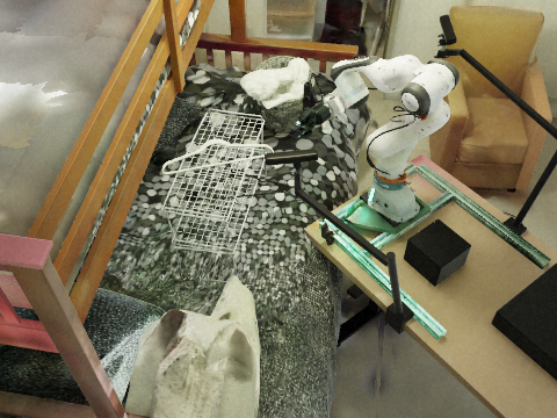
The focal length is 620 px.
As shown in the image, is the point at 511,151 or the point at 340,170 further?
the point at 511,151

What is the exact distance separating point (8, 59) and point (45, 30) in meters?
0.176

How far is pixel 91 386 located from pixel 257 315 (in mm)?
775

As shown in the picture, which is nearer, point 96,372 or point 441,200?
point 96,372

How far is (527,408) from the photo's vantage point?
2.054 meters

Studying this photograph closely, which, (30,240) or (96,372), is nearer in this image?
(30,240)

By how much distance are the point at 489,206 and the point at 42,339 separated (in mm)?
1883

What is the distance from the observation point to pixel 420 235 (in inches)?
93.29

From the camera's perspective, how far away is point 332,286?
2.586 m

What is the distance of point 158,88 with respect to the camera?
1.944 meters

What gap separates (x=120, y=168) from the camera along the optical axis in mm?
1709

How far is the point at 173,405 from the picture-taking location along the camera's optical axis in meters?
1.842

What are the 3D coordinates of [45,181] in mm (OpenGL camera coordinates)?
(-568, 67, -1504)

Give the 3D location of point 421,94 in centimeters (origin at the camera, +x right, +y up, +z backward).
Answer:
(45.2, 36.1, -196.6)

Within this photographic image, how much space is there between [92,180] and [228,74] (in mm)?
1744

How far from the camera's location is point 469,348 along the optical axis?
2.196 meters

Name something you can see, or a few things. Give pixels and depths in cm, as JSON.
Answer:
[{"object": "white cloth", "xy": [277, 85], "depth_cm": 265.5}]

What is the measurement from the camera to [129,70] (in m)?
1.655
